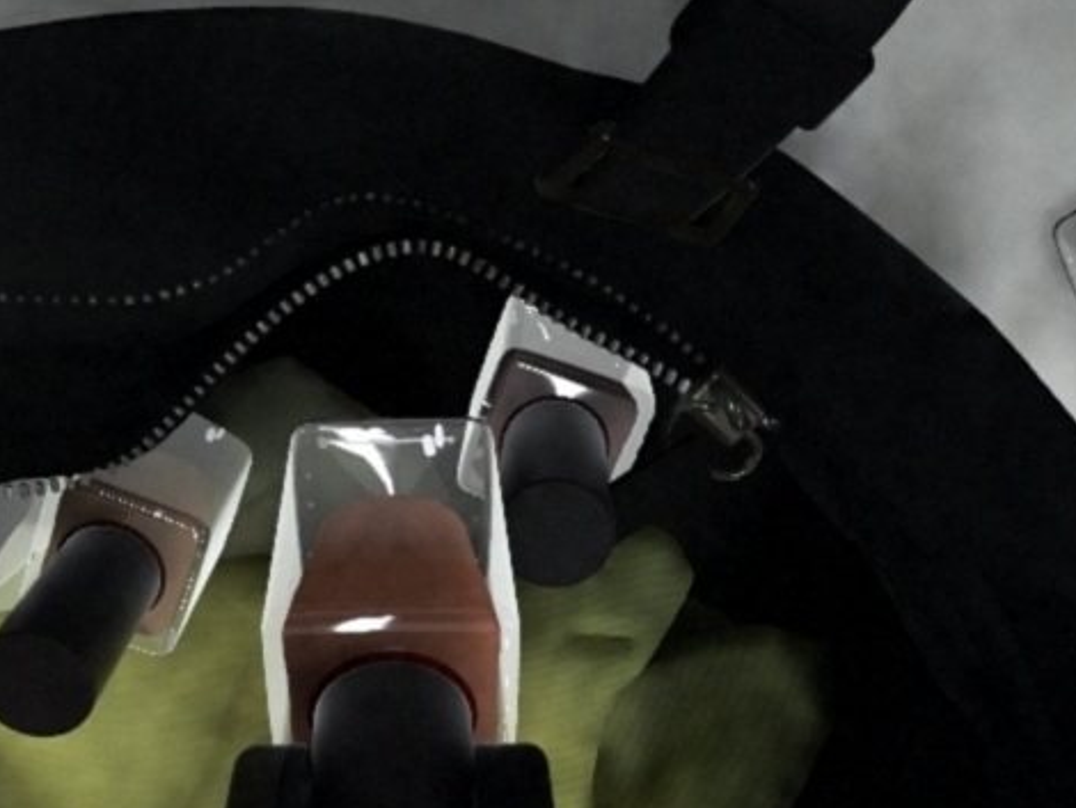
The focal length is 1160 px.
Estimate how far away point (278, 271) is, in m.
0.17
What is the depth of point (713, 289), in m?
0.16
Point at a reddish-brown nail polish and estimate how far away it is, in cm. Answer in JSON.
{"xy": [422, 587], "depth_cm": 12.2}
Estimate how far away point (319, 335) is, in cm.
23.7
